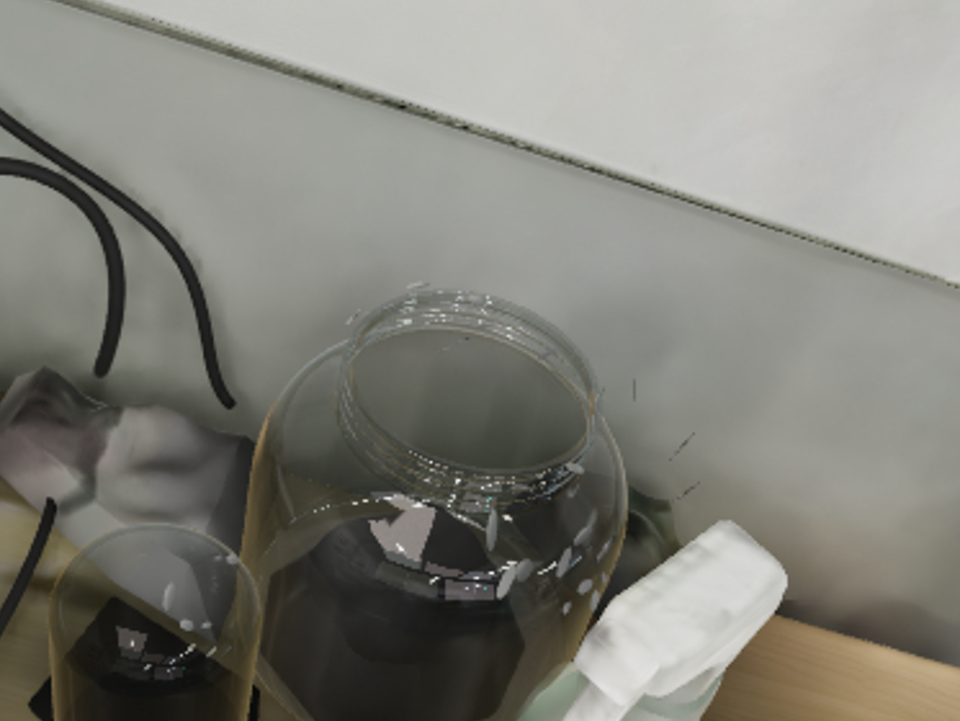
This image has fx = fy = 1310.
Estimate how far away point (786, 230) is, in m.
0.611
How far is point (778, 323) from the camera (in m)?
0.652
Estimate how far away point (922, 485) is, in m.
0.720
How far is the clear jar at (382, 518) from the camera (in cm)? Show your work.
Real span ≈ 16.6 cm
Edge pixels: (247, 501), (619, 549)
Apparent span = sqrt((619 - 247)^2 + (549 - 501)^2) = 375 px
Distance = focal length * real span / apparent span = 1310 * 16.6 / 375 = 58.0 cm
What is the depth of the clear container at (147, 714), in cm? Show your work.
Real span ≈ 8.1 cm
Edge pixels: (49, 652), (252, 681)
Apparent span = sqrt((252 - 49)^2 + (681 - 652)^2) = 205 px
Distance = focal length * real span / apparent span = 1310 * 8.1 / 205 = 51.8 cm
